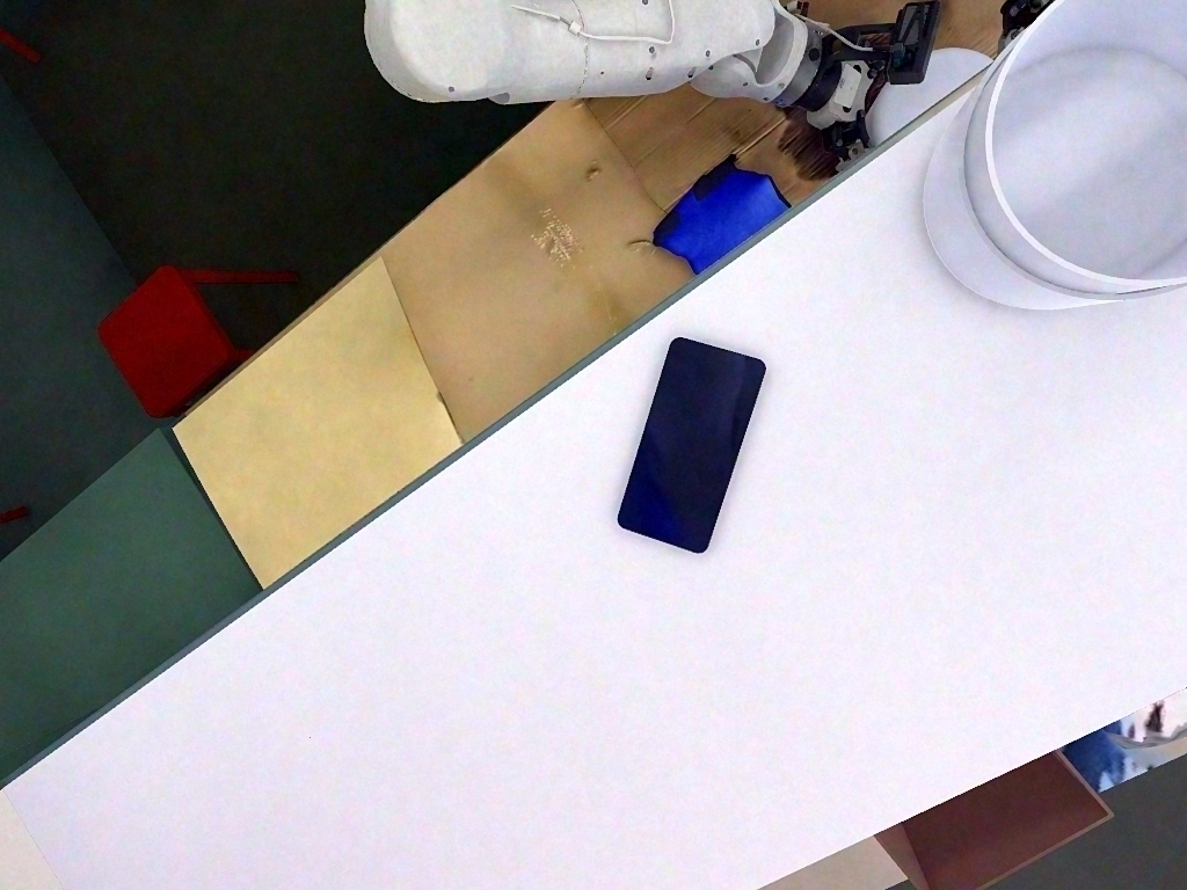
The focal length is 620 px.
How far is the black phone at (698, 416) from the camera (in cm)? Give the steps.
Physical size ~ 15.2 cm
Edges: (661, 541), (720, 347)
Size in pixels = sqrt((720 - 661)**2 + (541 - 347)**2) = 203 px
Distance from the camera = focal length * physical size / size in pixels = 620 * 15.2 / 203 = 46.4 cm
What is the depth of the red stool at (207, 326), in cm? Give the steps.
Physical size ~ 26.9 cm
Edges: (158, 268), (238, 362)
Size in pixels = sqrt((238 - 158)**2 + (362 - 268)**2) = 123 px
Distance from the camera = focal length * physical size / size in pixels = 620 * 26.9 / 123 = 135.6 cm
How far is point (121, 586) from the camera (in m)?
1.134
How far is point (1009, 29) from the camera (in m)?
0.676
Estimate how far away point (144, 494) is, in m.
1.107
